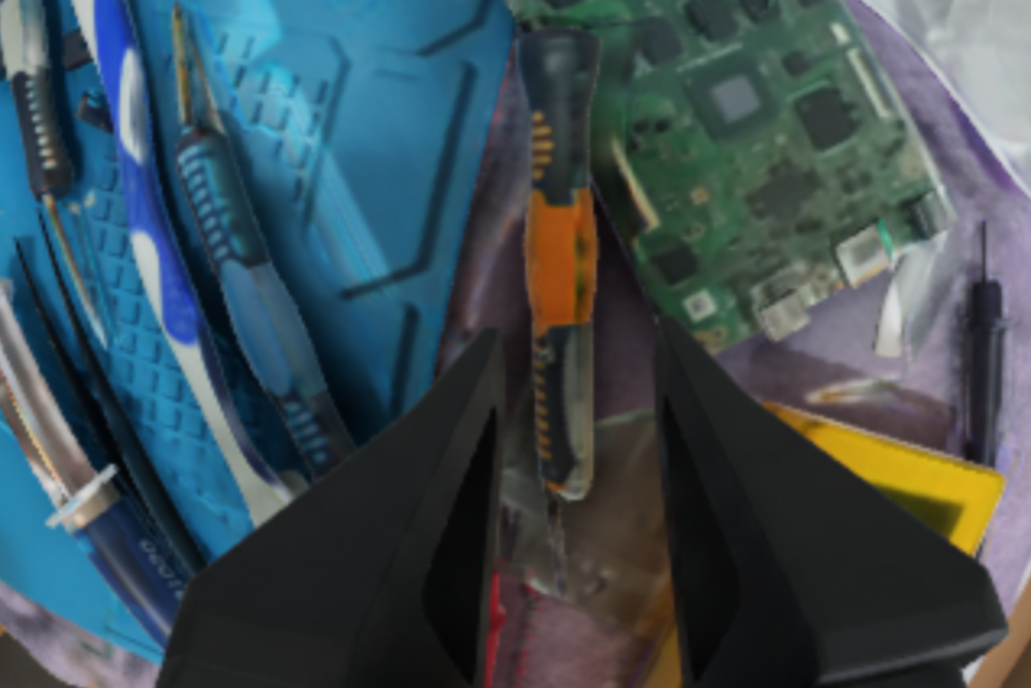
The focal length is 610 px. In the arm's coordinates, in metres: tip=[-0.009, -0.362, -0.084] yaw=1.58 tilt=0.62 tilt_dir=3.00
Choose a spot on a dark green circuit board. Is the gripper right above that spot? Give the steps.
Dark green circuit board: pixel (731, 196)
Going straight down, the gripper lands at: (573, 339)
Offset right in the image ≈ 0.037 m
Offset up in the image ≈ 0.031 m
Image right, in the arm's axes = (cos(yaw), sin(yaw)) = (cos(1.58), sin(1.58)) = (-0.009, 1.000)
Image up, in the arm's axes = (-sin(yaw), cos(yaw)) = (-1.000, -0.009)
Move = offset right × image right + offset up × image up = 0.037 × (-0.009, 1.000) + 0.031 × (-1.000, -0.009) = (-0.031, 0.037) m
Target = tip + move = (-0.009, -0.362) + (-0.031, 0.037) = (-0.040, -0.325) m
Length of the move = √((-0.031)² + 0.037²) = 0.048 m
Lined up (within 0.02 m)? 0.048 ≥ 0.02, so no
